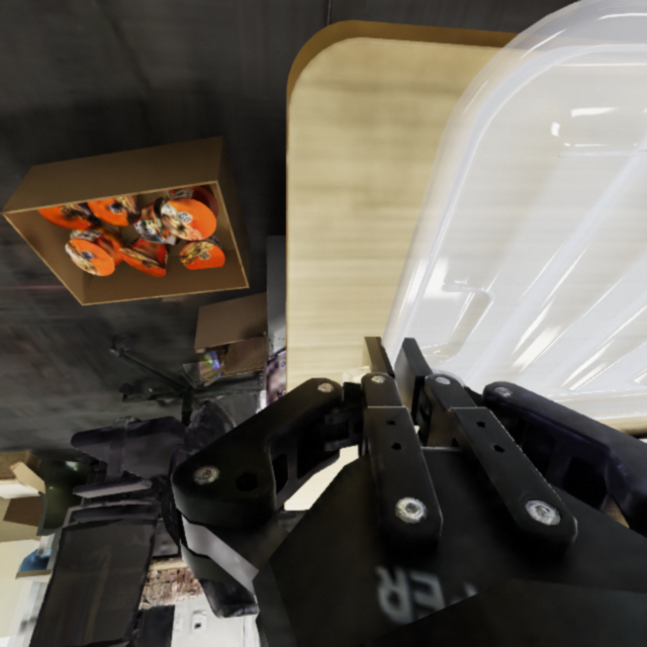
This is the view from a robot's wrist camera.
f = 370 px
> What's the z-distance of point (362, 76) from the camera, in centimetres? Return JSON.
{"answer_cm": 11.8}
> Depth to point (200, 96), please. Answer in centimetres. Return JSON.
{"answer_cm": 91.2}
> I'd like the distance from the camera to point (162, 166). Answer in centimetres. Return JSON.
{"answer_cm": 92.9}
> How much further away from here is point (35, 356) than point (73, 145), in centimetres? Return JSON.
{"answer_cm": 69.3}
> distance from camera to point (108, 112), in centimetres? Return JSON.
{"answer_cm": 91.7}
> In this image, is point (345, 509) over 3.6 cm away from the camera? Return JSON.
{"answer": true}
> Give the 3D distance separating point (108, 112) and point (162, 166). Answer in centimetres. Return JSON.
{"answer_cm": 18.1}
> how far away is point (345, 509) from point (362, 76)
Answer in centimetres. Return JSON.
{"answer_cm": 12.5}
